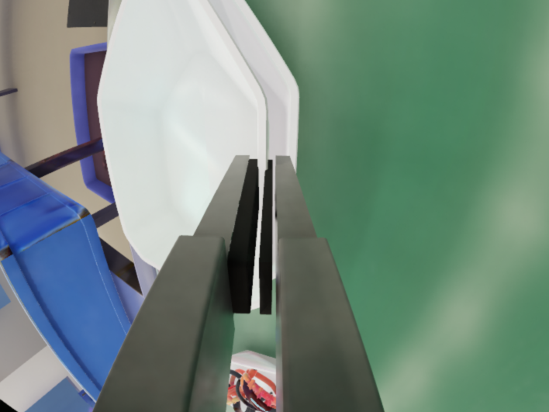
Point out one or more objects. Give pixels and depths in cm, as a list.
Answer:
- blue crate (62, 251): 22.9 cm
- black red looped bands (269, 403): 16.3 cm

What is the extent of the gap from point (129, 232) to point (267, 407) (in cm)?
14.6

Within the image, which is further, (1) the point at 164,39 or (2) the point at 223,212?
(1) the point at 164,39

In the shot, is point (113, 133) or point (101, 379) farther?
point (101, 379)

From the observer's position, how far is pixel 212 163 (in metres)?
0.113

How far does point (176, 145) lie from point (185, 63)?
0.121ft

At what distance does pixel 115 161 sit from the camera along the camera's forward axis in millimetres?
113

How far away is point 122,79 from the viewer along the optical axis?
0.095m

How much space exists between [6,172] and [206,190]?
1.643 ft

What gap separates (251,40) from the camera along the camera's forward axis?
8.7 cm

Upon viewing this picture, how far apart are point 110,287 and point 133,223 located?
229mm

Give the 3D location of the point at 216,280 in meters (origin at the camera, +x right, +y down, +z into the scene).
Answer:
(-0.007, 0.009, 0.032)

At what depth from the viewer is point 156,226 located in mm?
134

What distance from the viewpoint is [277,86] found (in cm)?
9.7

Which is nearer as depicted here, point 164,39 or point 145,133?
point 164,39

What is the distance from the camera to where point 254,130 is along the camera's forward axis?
97 millimetres

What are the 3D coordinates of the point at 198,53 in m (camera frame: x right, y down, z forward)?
(-0.029, -0.057, 0.094)

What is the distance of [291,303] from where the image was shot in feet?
0.092
